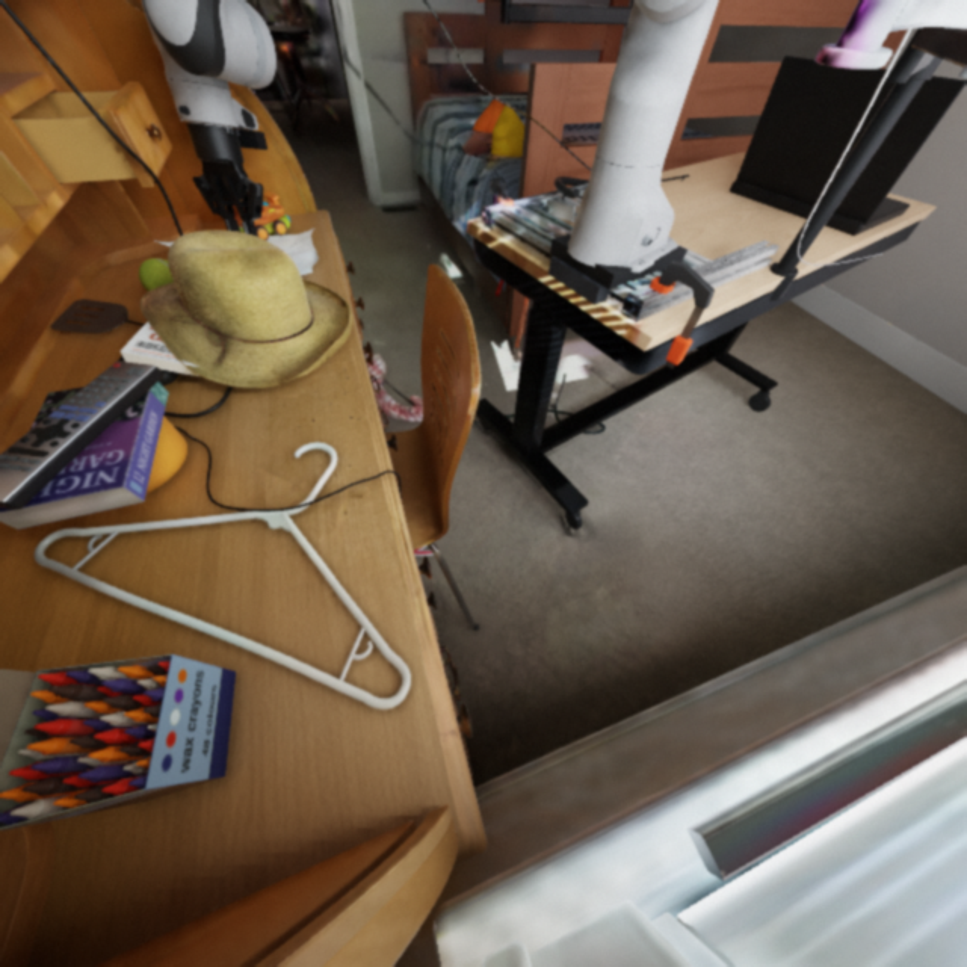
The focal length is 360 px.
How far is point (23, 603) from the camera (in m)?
0.344
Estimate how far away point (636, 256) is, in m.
0.664
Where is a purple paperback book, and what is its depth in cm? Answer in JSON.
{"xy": [108, 463], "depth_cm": 34.9}
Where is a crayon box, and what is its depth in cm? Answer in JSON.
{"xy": [182, 701], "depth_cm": 24.7}
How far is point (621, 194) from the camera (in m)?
0.582
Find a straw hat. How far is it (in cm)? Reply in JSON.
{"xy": [221, 322], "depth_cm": 50.5}
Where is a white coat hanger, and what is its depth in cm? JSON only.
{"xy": [174, 615], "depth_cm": 33.2}
